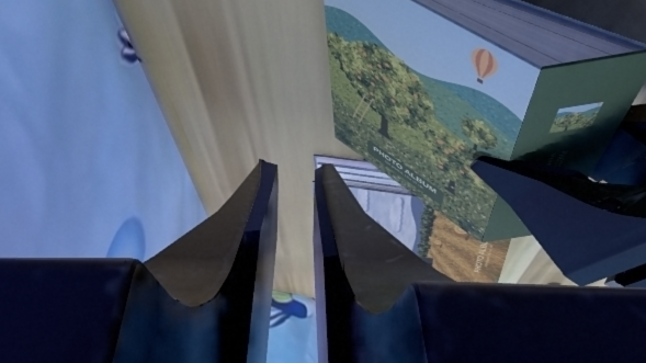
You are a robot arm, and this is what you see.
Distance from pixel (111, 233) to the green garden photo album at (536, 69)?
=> 320mm
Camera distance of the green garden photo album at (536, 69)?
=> 255mm
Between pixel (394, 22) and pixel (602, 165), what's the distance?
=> 140mm
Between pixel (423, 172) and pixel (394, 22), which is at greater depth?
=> pixel (423, 172)
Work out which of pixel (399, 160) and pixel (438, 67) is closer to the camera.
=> pixel (438, 67)
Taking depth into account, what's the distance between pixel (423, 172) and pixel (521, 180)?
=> 89mm
